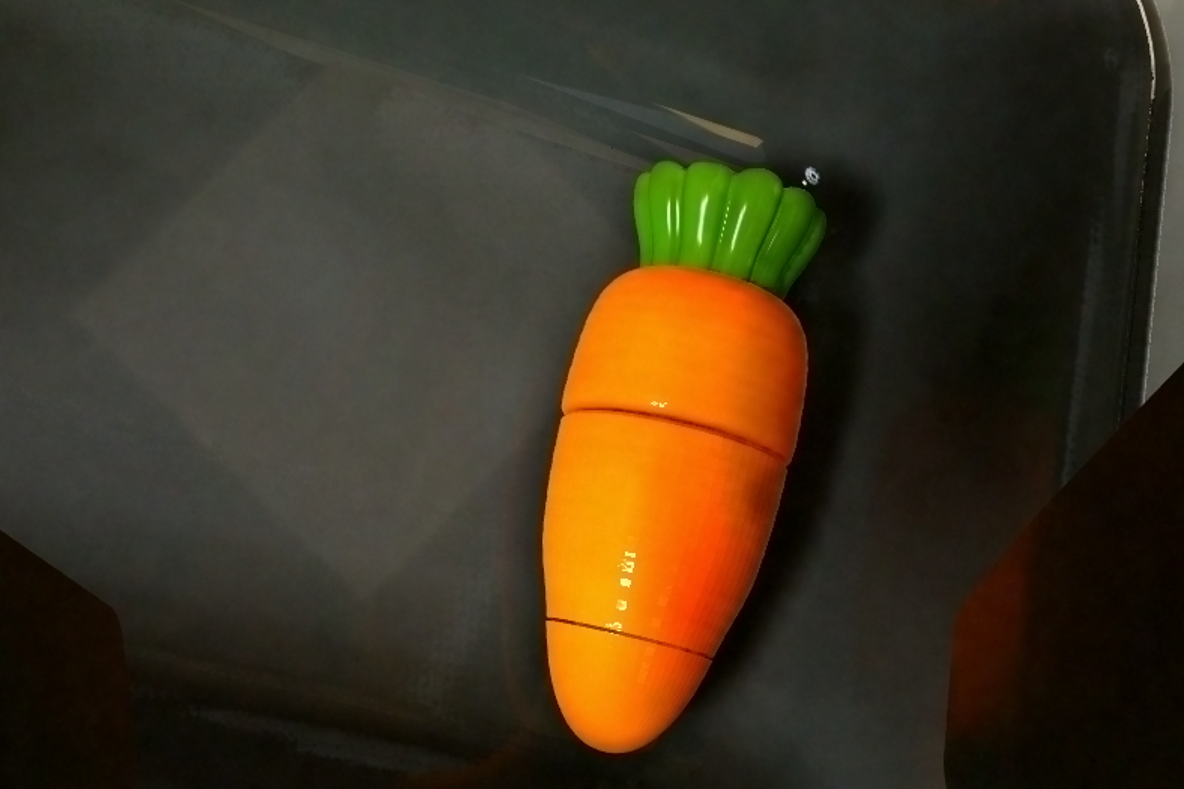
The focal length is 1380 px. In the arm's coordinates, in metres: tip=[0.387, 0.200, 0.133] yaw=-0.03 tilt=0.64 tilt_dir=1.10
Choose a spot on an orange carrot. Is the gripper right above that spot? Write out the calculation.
Orange carrot: pixel (670, 496)
Spot straight below the gripper: (341, 709)
Gap right in the image: about 0.041 m
Gap up in the image: about 0.029 m
Image right, in the arm's axes = (cos(yaw), sin(yaw)) = (cos(-0.03), sin(-0.03)) = (1.000, -0.030)
Image up, in the arm's axes = (-sin(yaw), cos(yaw)) = (0.030, 1.000)
Move = gap right * image right + gap up * image up = 0.041 * (1.000, -0.030) + 0.029 * (0.030, 1.000) = (0.042, 0.028) m
Goal = tip + move = (0.387, 0.200) + (0.042, 0.028) = (0.429, 0.228) m
Length of the move = sqrt(0.042^2 + 0.028^2) = 0.050 m
Lined up (within 0.02 m)? 0.050 >= 0.02, so no
